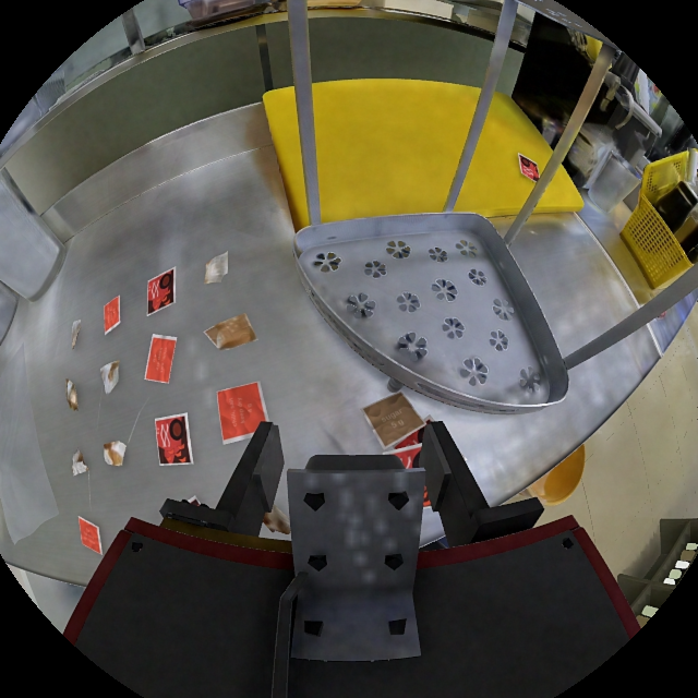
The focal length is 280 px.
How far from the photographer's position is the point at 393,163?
329 millimetres

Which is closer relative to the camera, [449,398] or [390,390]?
[449,398]

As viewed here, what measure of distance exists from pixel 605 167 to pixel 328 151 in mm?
653

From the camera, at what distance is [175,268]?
1.048 feet

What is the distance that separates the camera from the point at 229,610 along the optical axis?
4.1 cm

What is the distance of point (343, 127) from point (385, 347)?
0.349 m

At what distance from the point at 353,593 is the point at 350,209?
1.148ft

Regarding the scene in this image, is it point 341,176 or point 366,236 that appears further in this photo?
point 341,176

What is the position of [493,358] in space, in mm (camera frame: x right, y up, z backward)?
(139, -9, -243)

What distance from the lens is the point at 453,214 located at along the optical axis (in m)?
0.278

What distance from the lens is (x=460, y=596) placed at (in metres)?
0.045

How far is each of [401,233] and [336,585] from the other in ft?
1.044

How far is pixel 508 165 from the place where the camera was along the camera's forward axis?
0.356m

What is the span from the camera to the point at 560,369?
215 millimetres

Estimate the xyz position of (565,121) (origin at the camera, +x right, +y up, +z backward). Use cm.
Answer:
(47.8, 50.2, -33.1)

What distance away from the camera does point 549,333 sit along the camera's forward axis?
0.225 metres

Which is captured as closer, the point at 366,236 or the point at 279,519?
the point at 279,519
